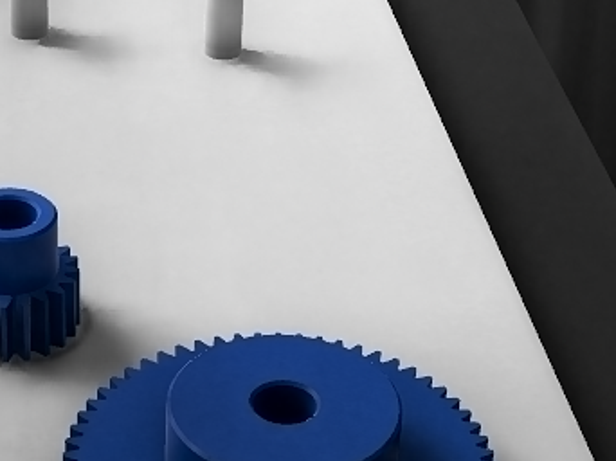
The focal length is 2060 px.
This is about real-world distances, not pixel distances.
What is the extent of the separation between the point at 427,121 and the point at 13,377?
111mm

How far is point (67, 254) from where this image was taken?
0.334 metres

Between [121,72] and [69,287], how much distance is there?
89 millimetres

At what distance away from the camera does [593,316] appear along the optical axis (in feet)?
1.171

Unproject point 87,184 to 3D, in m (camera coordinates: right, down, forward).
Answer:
(-0.040, -0.008, 0.370)

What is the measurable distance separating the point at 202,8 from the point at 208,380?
156 millimetres

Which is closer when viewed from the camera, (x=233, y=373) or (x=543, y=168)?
(x=233, y=373)

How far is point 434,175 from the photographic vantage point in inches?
14.96

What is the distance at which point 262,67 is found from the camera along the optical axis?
411 millimetres

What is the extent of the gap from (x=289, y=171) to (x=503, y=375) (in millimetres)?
69

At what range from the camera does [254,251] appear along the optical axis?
356 mm

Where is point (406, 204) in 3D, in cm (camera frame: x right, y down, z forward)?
(1.8, -0.5, 37.1)

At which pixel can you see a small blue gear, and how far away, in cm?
(33,307), 32.3 cm

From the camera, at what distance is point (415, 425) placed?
0.301 meters

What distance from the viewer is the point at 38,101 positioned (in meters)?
0.394

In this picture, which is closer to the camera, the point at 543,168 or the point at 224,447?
the point at 224,447

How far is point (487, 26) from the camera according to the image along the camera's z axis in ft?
1.465
